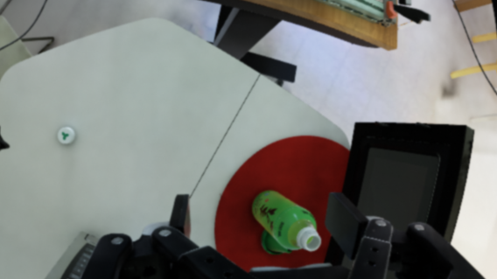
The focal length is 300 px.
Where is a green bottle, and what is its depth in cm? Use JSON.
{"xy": [294, 228], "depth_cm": 41.9}
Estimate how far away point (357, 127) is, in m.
0.56
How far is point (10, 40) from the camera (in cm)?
65.5
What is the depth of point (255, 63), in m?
1.15
